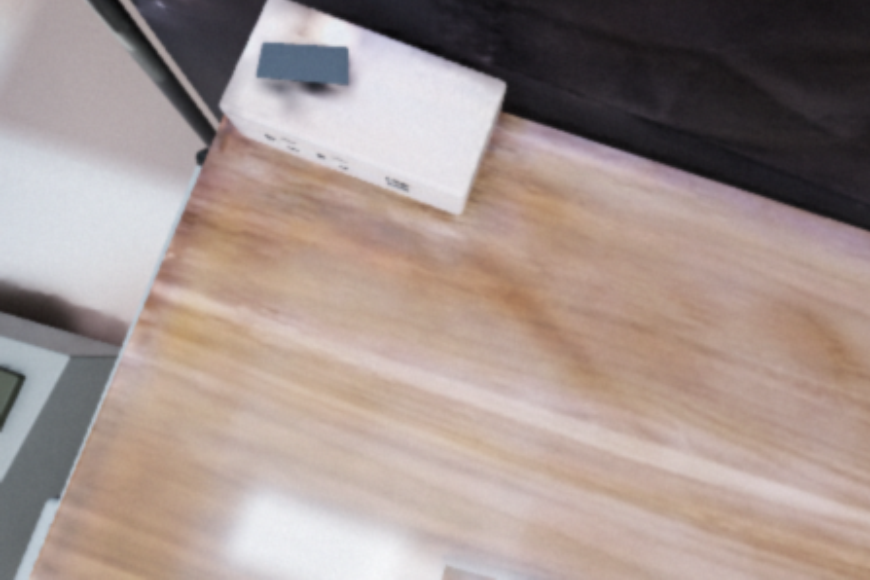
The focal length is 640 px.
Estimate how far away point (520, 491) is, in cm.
37.1
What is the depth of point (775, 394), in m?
0.392
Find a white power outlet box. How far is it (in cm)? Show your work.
Location: (436, 135)
Endpoints: (241, 58), (486, 151)
Span in the image = √((486 − 241)² + (151 − 58)²) = 262 px
Real span ≈ 13.9 cm
Depth = focal length × real span ÷ span in the image = 640 × 13.9 ÷ 262 = 34.0 cm
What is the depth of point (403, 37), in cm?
43.2
